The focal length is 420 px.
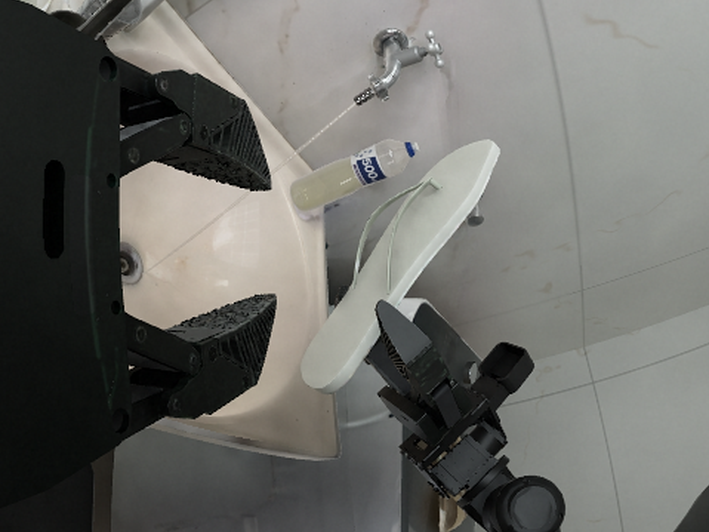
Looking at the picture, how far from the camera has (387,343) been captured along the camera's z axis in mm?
319

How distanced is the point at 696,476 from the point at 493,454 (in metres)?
1.61

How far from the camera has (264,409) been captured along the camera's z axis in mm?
462

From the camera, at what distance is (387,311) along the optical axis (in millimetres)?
320

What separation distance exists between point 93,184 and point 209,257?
2.042 ft

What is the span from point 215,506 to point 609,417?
158.5 centimetres

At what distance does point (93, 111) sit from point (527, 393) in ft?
6.53

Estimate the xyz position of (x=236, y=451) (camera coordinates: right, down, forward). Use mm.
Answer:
(-260, 395, 826)

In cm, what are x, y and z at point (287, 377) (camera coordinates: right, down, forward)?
(-8.9, 14.5, 53.8)

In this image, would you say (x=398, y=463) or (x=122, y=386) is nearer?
(x=122, y=386)

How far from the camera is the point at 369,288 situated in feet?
1.19

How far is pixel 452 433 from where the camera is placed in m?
0.39

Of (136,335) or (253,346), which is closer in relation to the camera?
(136,335)

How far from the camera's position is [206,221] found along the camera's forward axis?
2.188ft

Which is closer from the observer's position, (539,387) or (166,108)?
(166,108)

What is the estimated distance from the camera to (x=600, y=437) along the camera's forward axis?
1501mm

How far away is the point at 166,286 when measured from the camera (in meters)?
0.60
